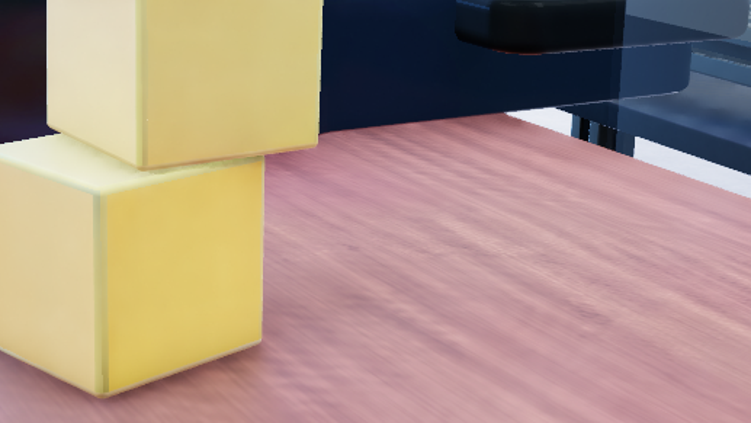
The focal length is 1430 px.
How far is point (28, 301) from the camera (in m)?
0.198
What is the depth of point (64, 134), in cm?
20.9
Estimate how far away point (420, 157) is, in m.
0.324
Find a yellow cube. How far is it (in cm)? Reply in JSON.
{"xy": [86, 269], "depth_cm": 18.8}
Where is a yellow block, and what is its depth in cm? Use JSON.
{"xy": [180, 39], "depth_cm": 19.0}
